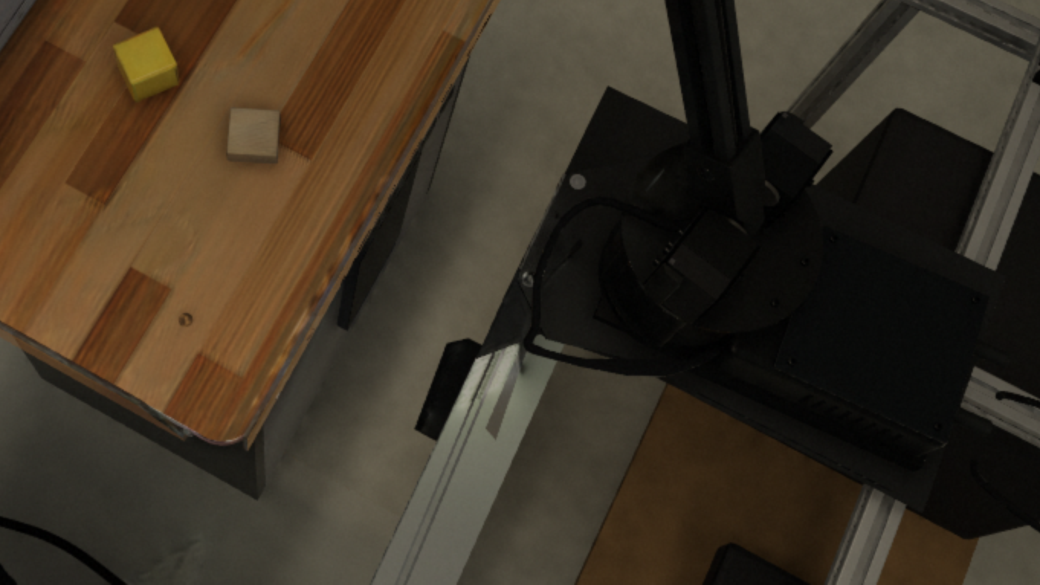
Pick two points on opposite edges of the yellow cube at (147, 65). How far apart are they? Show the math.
Physical size ≈ 3.9 cm
Edge pixels: (134, 35), (159, 93)
Size in pixels = sqrt((159 - 134)^2 + (93 - 35)^2) = 63 px
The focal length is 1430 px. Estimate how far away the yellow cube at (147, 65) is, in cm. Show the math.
Distance from the camera = focal length * physical size / size in pixels = 1430 * 3.9 / 63 = 88.5 cm
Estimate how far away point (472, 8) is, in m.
0.906
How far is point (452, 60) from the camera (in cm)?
89.2
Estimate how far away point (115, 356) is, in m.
0.816
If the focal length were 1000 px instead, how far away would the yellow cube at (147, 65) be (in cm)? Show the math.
Distance from the camera = focal length * physical size / size in pixels = 1000 * 3.9 / 63 = 61.9 cm
